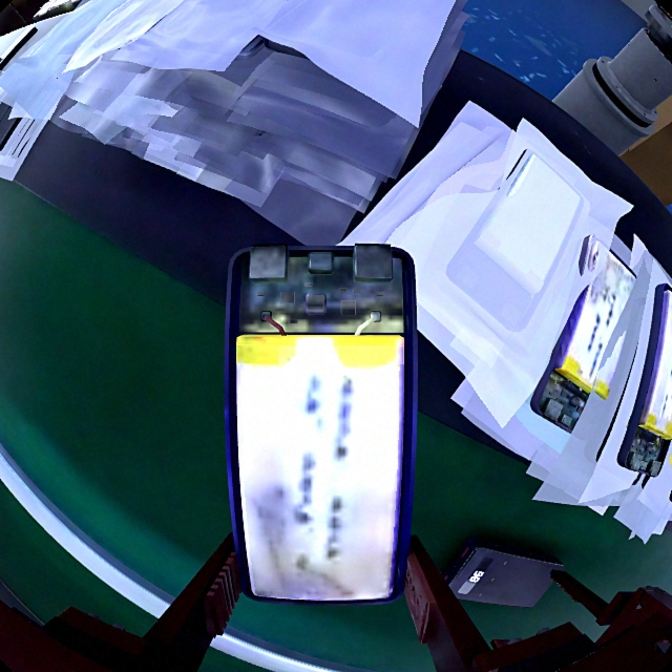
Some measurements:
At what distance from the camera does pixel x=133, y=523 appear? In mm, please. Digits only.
237
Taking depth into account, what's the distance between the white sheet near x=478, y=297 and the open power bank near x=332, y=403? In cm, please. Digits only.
12.4
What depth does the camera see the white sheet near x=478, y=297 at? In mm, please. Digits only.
178
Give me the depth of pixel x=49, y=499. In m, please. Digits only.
0.235
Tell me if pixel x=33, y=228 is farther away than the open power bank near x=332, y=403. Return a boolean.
True
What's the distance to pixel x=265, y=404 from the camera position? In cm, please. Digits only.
9.9
